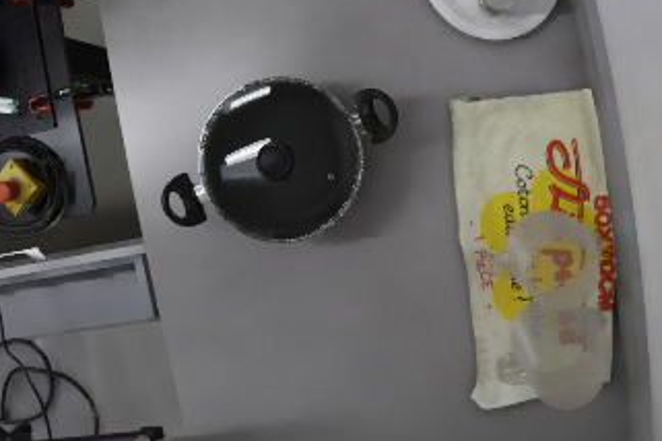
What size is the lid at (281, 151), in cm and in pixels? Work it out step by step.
Actual size ≈ 24.4 cm
Edge pixels: (281, 76), (281, 243)
Apparent size = 243 − 76 = 167 px
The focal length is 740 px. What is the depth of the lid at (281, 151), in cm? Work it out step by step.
Distance from the camera = focal length × actual size / apparent size = 740 × 24.4 / 167 = 108.1 cm
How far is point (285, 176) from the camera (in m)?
1.057
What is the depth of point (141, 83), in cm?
122.1
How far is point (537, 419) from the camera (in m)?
1.163
